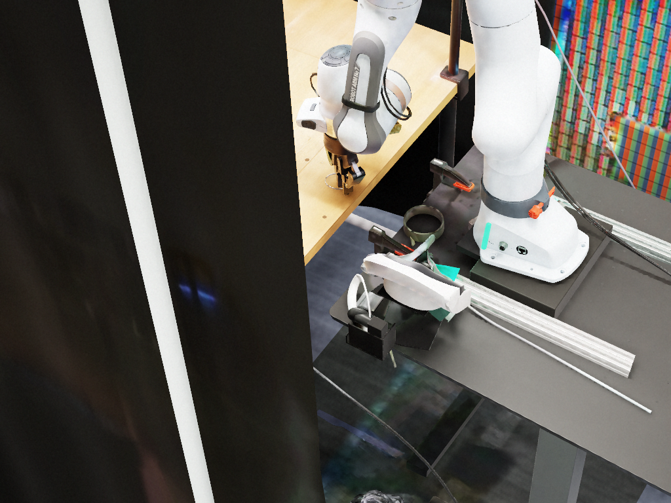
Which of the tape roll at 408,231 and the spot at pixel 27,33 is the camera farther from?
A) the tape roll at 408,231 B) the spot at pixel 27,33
A) the tape roll at 408,231
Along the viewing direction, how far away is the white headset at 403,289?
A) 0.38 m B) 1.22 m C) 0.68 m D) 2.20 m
D) 2.20 m
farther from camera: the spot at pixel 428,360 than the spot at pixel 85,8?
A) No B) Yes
B) Yes
